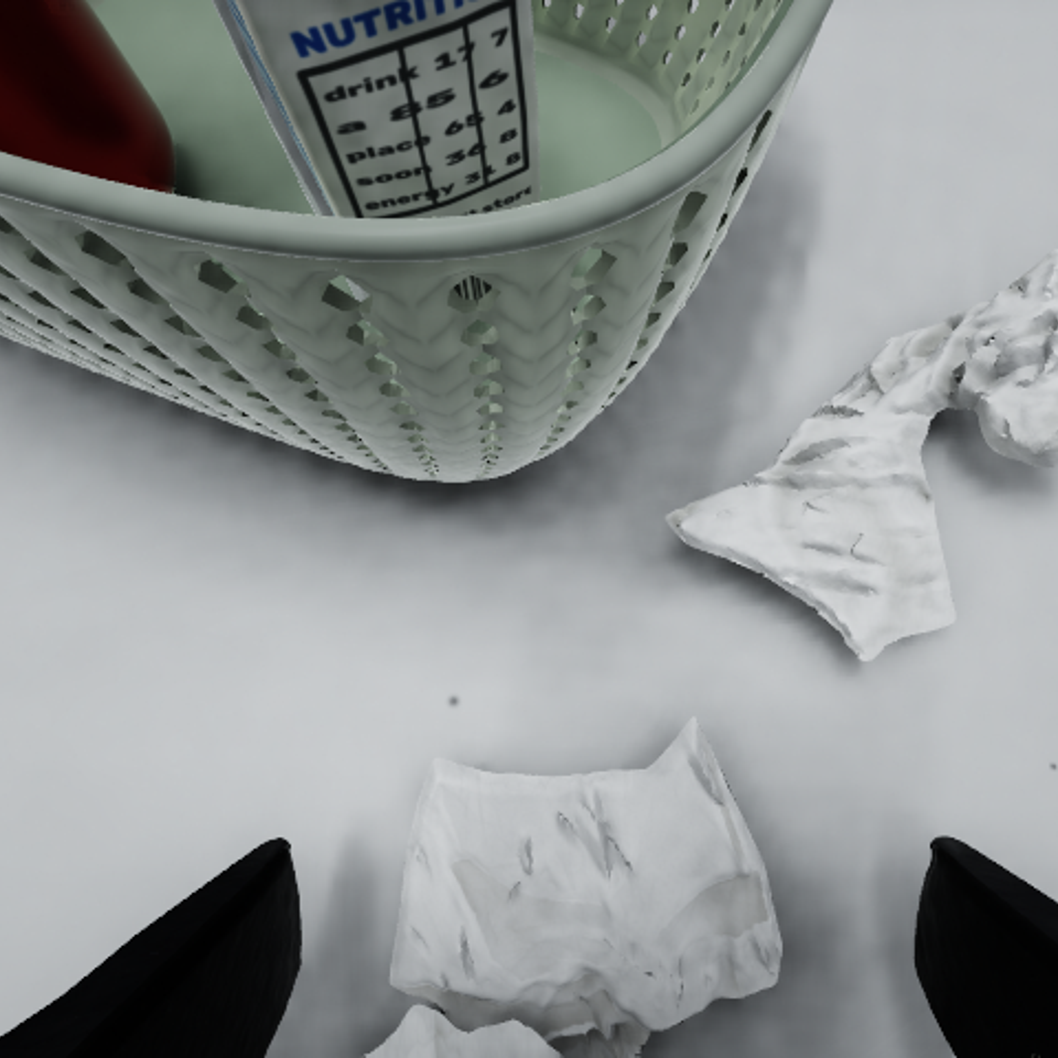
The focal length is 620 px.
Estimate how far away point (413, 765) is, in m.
0.122
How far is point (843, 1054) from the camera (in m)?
0.111
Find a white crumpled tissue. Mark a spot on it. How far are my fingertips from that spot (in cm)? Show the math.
Where the fingertips would meet: pixel (612, 912), depth ≈ 9.3 cm
White crumpled tissue: pixel (679, 911), depth ≈ 10.5 cm
Forward = object depth - fingertip depth = 10.5 - 9.3 = 1.2 cm
Right of the fingertips ≈ 1.2 cm
Down from the fingertips ≈ 0.8 cm
Distance = √(forward² + right² + down²) = √(1.2² + 1.2² + 0.8²) = 1.9 cm
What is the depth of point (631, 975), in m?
0.101
